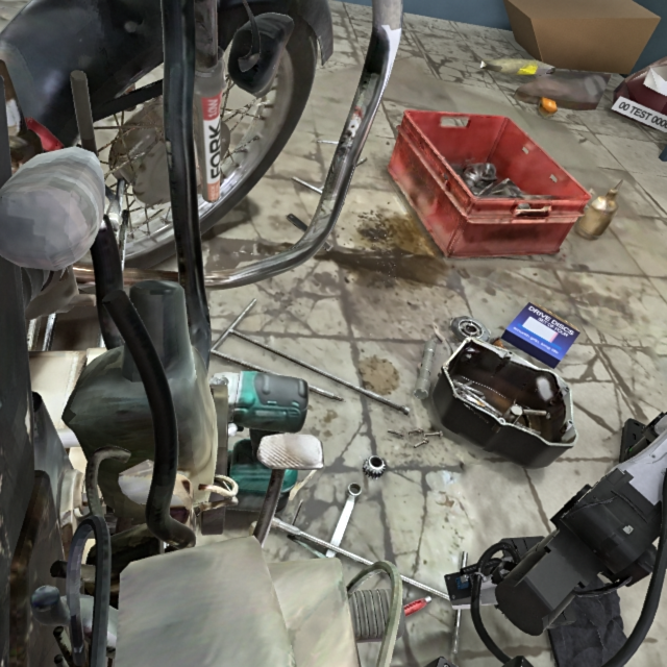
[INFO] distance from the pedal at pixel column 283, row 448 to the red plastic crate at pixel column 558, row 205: 107.7 centimeters
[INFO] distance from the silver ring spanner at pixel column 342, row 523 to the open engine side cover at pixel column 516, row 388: 43.6 centimeters
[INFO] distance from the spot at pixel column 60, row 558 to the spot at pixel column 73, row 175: 16.0 centimeters
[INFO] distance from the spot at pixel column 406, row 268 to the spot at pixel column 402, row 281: 5.4 centimeters
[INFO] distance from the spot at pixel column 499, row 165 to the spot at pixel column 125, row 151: 116.2 centimeters
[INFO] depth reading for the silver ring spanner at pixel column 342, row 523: 78.3 centimeters
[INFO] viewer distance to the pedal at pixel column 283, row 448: 50.0 centimeters
